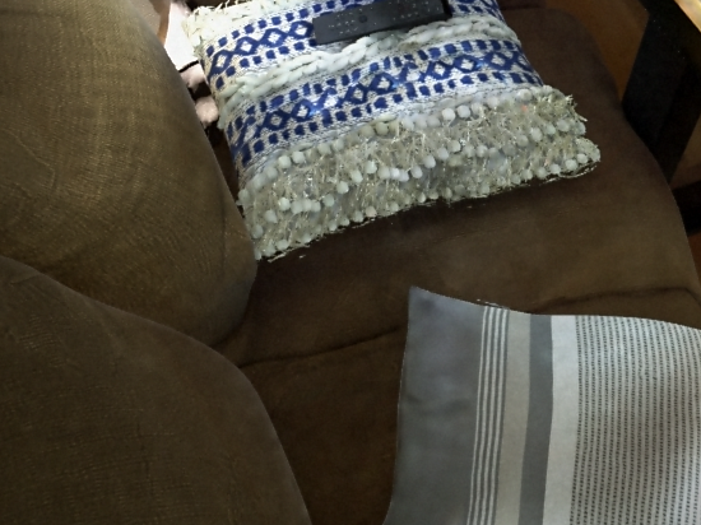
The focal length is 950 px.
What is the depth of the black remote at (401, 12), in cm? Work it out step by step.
Physical size ≈ 18.1 cm
Opposite edges: (315, 34), (448, 1)
Size in the image = √((448 − 315)² + (34 − 1)²) = 137 px
Distance = focal length × physical size / size in the image = 950 × 18.1 / 137 = 125.5 cm
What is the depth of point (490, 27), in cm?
125.7
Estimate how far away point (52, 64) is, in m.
0.954
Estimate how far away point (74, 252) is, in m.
0.901
